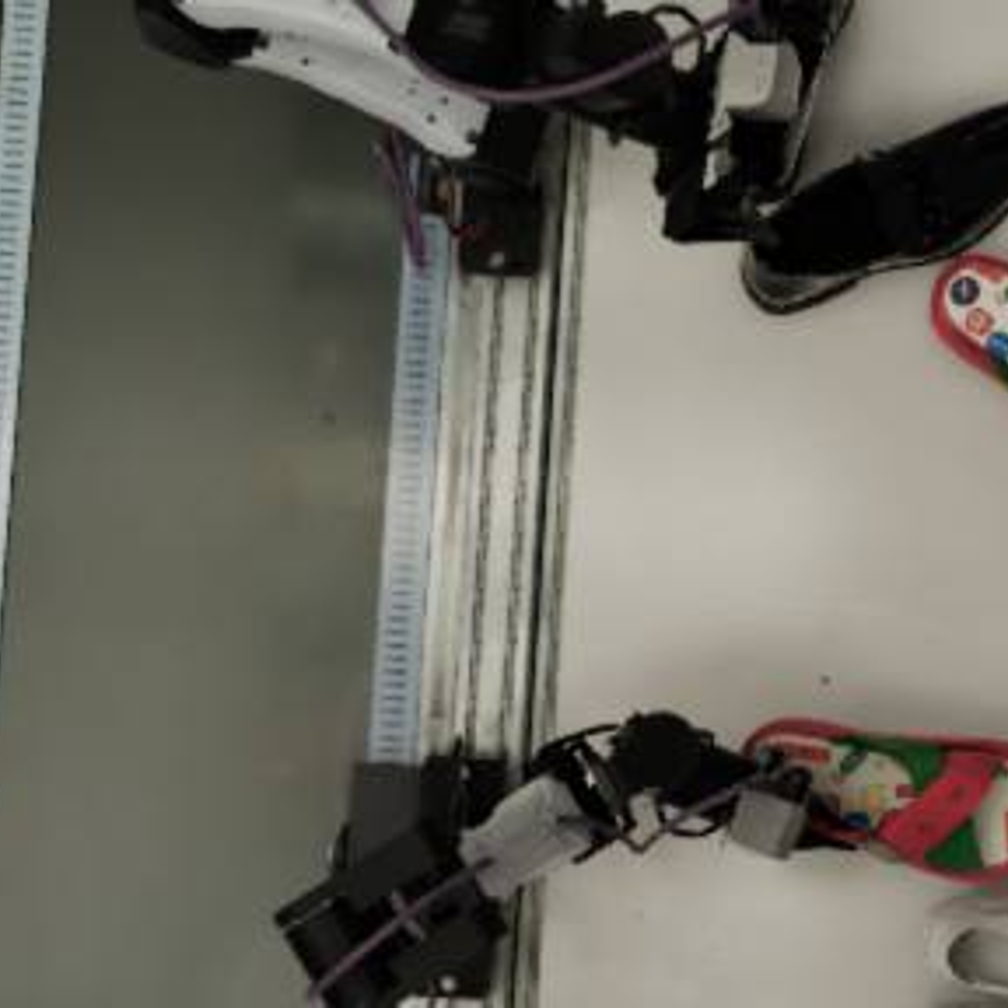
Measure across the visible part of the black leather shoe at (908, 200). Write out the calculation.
Real size ~ 10.4 cm
Edge pixels: (888, 147), (931, 261)
Size in pixels = sqrt((931 - 888)**2 + (261 - 147)**2) = 122 px
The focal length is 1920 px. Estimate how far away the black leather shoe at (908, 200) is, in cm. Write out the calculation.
Depth = focal length * real size / size in pixels = 1920 * 10.4 / 122 = 163.7 cm
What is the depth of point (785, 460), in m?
1.65
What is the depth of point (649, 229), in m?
1.67
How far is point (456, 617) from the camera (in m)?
1.66
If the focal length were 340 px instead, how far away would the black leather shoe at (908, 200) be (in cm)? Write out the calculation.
Depth = focal length * real size / size in pixels = 340 * 10.4 / 122 = 29.0 cm
